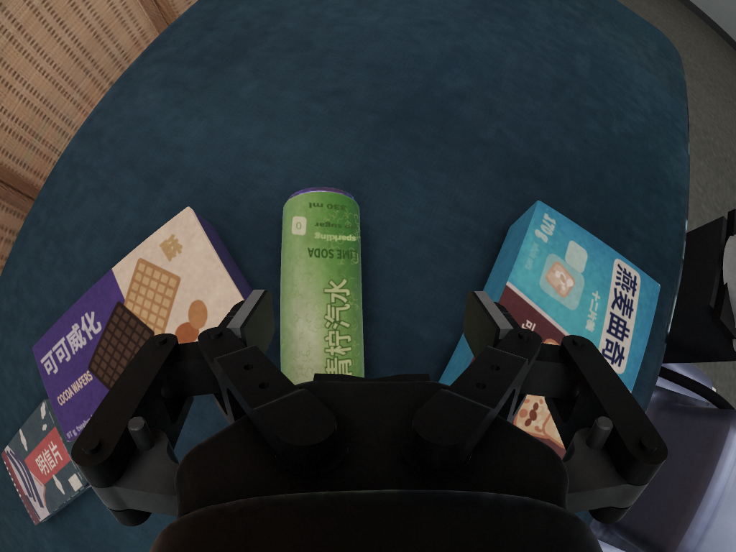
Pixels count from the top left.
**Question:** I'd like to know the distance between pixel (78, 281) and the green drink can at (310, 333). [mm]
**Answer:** About 269 millimetres

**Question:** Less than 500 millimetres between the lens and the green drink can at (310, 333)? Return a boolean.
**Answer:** True

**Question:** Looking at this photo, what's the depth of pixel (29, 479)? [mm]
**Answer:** About 204 millimetres

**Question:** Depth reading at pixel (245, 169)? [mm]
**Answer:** About 293 millimetres

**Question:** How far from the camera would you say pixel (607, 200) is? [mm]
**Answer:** About 287 millimetres

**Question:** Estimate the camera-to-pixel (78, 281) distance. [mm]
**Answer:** About 272 millimetres

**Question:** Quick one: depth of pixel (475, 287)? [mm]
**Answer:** About 270 millimetres

